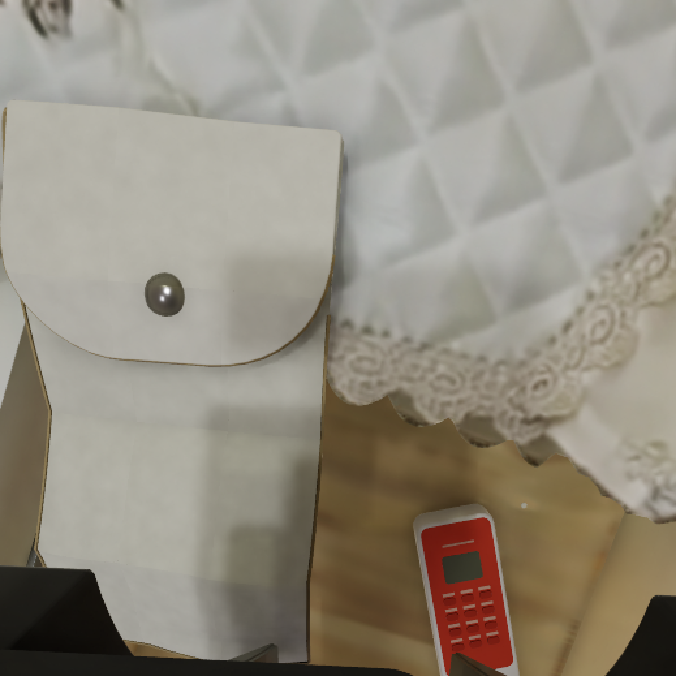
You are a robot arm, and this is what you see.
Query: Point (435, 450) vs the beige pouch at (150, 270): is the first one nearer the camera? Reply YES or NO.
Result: NO
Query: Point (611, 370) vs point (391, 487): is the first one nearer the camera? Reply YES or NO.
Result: YES
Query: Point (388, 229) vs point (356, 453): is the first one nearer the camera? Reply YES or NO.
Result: YES
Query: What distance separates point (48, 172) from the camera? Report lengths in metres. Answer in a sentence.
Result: Its depth is about 0.123 m.
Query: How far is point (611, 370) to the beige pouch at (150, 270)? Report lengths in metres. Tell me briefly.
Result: About 0.143 m, straight-line.
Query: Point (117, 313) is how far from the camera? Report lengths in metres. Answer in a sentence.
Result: I'd say 0.122 m.
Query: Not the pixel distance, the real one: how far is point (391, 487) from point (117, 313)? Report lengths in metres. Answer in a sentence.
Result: My estimate is 0.201 m.
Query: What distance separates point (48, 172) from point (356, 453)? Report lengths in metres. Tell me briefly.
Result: 0.207 m
